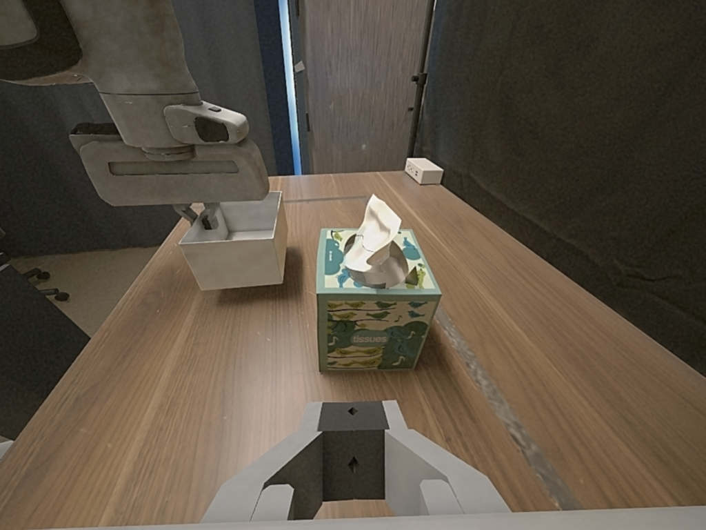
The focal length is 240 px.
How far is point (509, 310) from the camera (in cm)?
36.3
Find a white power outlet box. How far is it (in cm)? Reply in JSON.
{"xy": [424, 170], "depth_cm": 74.7}
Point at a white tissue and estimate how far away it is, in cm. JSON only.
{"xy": [358, 253], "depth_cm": 22.9}
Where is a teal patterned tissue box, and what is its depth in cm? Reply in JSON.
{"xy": [360, 339], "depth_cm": 24.4}
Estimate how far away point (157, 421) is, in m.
0.24
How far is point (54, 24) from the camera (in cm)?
18.8
